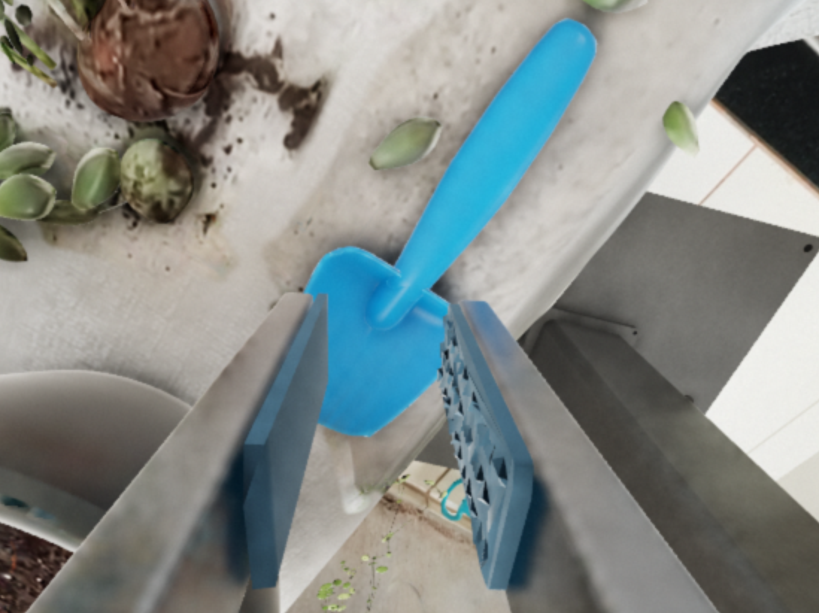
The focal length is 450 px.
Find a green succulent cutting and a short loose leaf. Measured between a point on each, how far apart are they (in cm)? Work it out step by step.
Green succulent cutting: pixel (152, 163), depth ~ 17.7 cm
Short loose leaf: pixel (679, 114), depth ~ 16.4 cm
Gap in the image plane ~ 19.9 cm
Depth gap = 17.7 - 16.4 = 1.3 cm
Total distance = sqrt(gap in the image plane**2 + depth gap**2) = sqrt(19.9**2 + 1.3**2) = 19.9 cm
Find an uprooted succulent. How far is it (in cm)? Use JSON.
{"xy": [178, 46], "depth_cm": 14.6}
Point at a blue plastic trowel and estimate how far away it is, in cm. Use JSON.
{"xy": [391, 336], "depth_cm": 21.4}
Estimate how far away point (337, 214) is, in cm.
19.1
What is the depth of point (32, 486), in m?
0.124
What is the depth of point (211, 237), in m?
0.199
